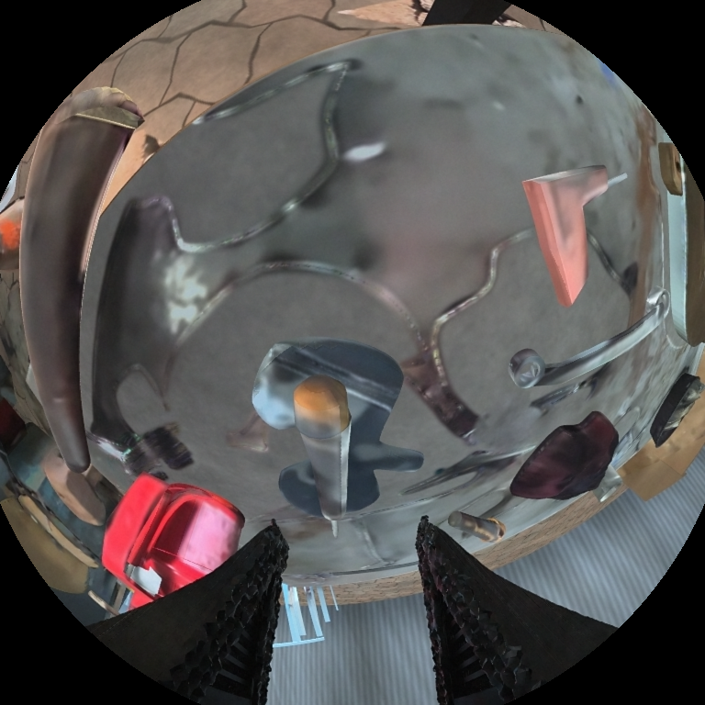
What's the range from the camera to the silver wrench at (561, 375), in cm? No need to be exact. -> 13 centimeters
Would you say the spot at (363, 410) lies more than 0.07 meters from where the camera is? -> yep
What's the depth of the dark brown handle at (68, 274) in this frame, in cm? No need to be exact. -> 7 centimeters
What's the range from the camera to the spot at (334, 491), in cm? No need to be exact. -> 14 centimeters
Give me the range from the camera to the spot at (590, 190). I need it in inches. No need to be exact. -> 3 inches
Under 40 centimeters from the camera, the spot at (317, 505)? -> yep
